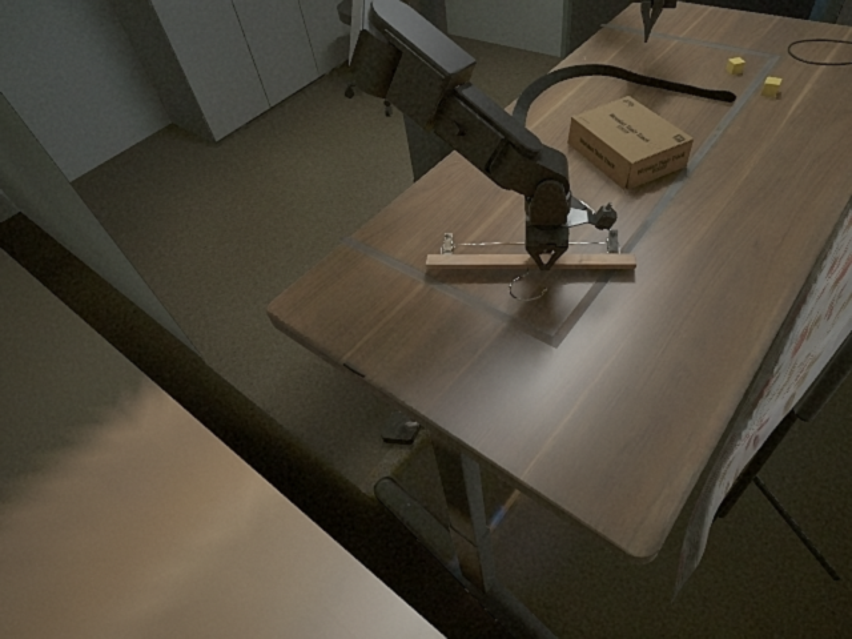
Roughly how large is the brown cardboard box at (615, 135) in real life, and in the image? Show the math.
Real size ~ 22.1 cm
Edges: (582, 113), (670, 172)
Apparent size = sqrt((670 - 582)**2 + (172 - 113)**2) = 106 px
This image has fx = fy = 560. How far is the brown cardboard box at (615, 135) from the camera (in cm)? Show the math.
Distance = focal length * real size / apparent size = 560 * 22.1 / 106 = 116.8 cm
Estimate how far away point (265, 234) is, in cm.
254.6
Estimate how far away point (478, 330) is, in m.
0.910
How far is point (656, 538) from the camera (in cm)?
66.9
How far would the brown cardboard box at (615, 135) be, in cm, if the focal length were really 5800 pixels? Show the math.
Distance = focal length * real size / apparent size = 5800 * 22.1 / 106 = 1209.2 cm
